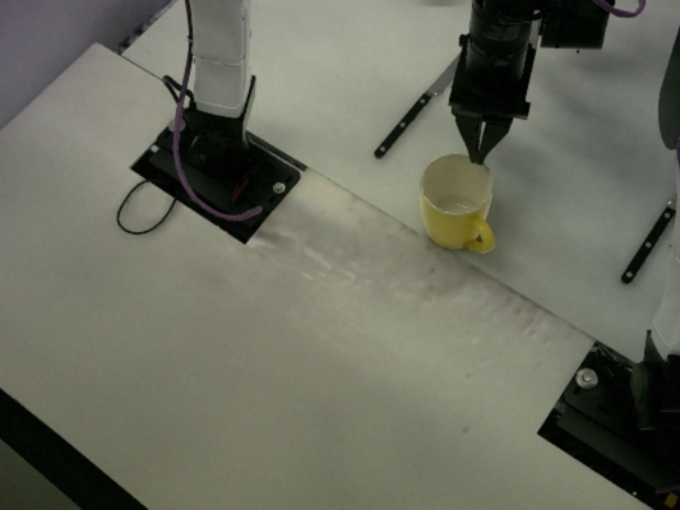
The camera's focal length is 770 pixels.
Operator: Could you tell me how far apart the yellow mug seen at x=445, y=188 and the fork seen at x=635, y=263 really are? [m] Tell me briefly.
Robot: I'd say 0.240 metres.
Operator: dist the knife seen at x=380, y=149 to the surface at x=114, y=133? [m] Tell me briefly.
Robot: About 0.362 metres, straight-line.
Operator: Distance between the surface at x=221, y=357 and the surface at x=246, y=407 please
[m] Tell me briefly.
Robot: It's about 0.068 metres.
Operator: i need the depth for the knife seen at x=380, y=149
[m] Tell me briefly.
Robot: Depth: 0.993 metres.
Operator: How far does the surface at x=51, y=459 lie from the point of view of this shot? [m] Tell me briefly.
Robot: I'd estimate 0.906 metres.
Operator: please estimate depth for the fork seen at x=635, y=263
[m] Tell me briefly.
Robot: Close to 0.891 metres.
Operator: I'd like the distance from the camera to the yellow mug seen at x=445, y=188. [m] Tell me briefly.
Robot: It's roughly 0.929 metres from the lens.
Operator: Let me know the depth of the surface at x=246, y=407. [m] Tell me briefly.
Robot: It's 0.859 metres away.
